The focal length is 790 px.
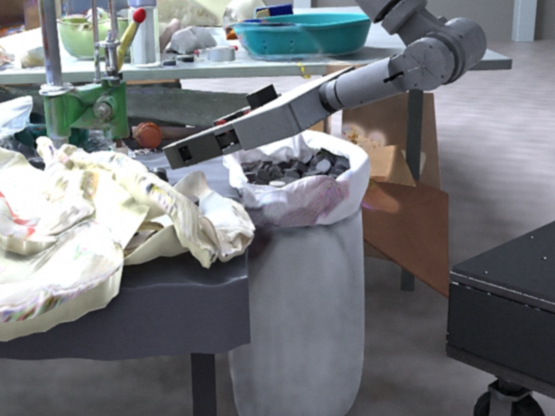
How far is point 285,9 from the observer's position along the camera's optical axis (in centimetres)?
236.8

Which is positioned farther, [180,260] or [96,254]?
[180,260]

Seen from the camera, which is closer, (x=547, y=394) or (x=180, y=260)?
(x=180, y=260)

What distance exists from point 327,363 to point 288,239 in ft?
0.929

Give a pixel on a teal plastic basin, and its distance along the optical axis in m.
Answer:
[329, 32], 1.934 m

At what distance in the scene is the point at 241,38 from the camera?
6.667 ft

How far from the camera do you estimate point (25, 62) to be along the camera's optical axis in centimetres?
189.5

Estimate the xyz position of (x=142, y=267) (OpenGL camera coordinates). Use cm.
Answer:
(-19.9, -8.8, -114.8)

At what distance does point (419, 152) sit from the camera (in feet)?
7.602

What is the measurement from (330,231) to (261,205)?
0.496 feet

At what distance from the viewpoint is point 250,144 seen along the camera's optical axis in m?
1.105

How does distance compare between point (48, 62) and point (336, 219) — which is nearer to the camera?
point (48, 62)

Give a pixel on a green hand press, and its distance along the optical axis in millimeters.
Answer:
(101,101), 1398 millimeters

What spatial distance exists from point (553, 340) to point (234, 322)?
60.6 cm

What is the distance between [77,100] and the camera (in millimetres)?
1400

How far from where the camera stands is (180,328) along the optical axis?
110.1cm

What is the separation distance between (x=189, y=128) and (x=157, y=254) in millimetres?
861

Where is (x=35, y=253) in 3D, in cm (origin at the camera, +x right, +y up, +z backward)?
(-34.5, -6.5, -110.1)

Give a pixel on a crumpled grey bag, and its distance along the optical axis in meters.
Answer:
(193, 42), 2.124 meters

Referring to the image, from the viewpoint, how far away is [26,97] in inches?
64.73
